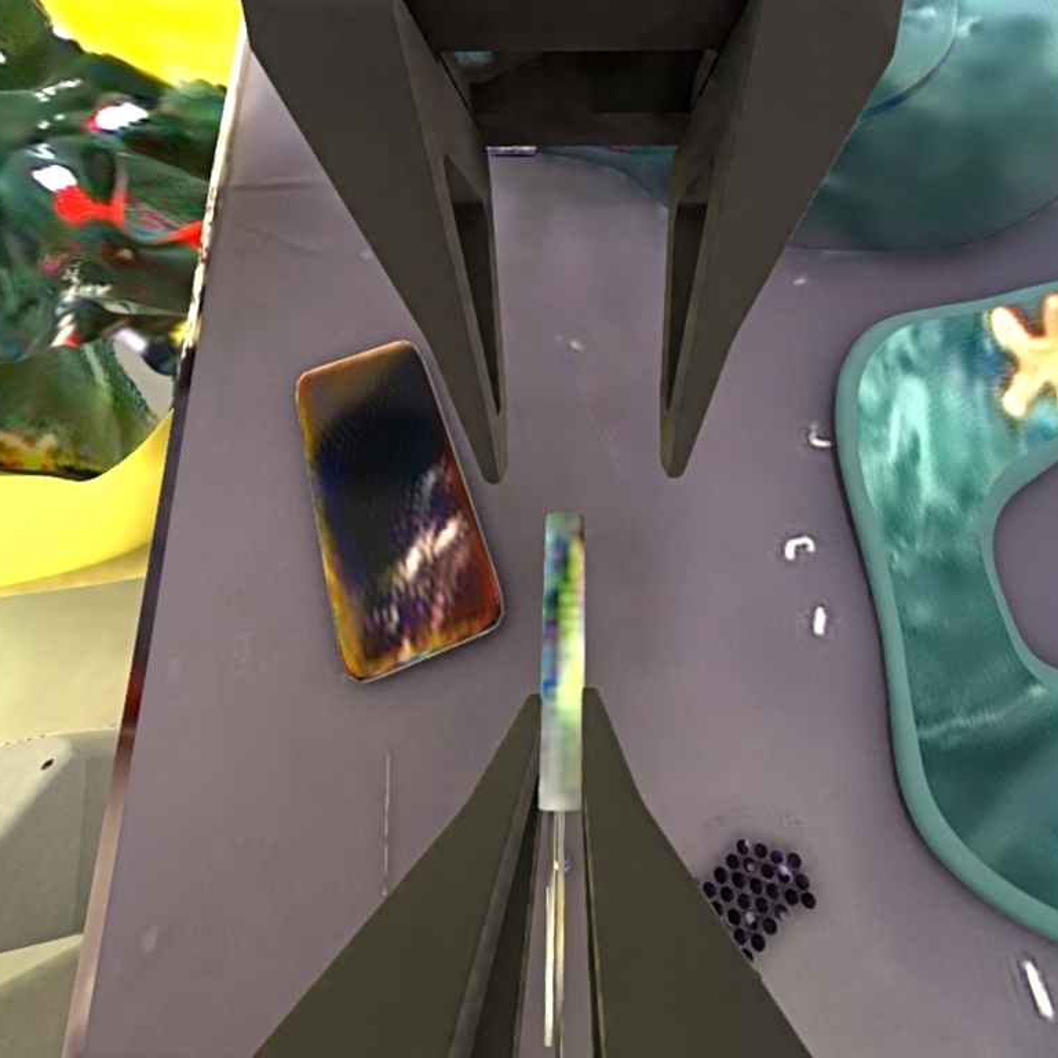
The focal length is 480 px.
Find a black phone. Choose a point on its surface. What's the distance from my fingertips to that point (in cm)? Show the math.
Where the fingertips would meet: pixel (562, 712), depth ≈ 10.5 cm
Black phone: pixel (408, 601), depth ≈ 21.6 cm
Forward = object depth − fingertip depth = 21.6 − 10.5 = 11.1 cm
Right of the fingertips ≈ -7.4 cm
Down from the fingertips ≈ -0.7 cm
Total distance = √(forward² + right² + down²) = √(11.1² + (-7.4)² + (-0.7)²) = 13.4 cm
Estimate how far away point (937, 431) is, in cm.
23.7
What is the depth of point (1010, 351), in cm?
25.2
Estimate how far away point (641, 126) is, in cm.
10.8
